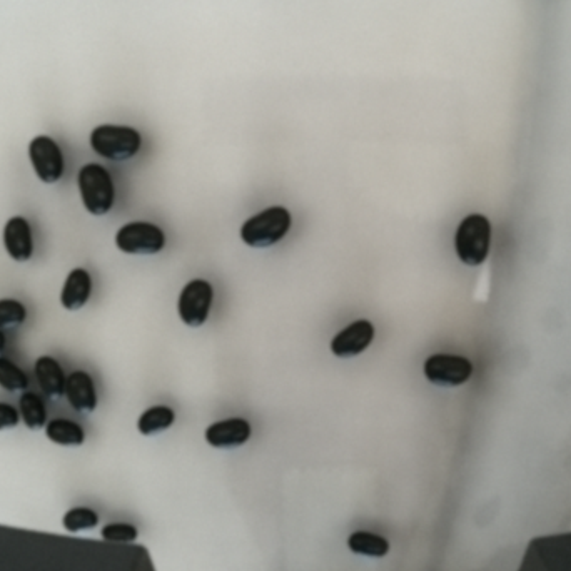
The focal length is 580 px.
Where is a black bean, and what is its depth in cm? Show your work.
Pixel: (446, 366)
Opposite edges: (422, 367), (472, 373)
Apparent size = √((472 - 422)² + (373 - 367)²) = 50 px
True size ≈ 1.0 cm
Distance from the camera = focal length · true size / apparent size = 580 · 1.0 / 50 = 11.6 cm
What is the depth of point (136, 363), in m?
0.11
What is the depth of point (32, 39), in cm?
9.8
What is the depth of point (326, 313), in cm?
11.3
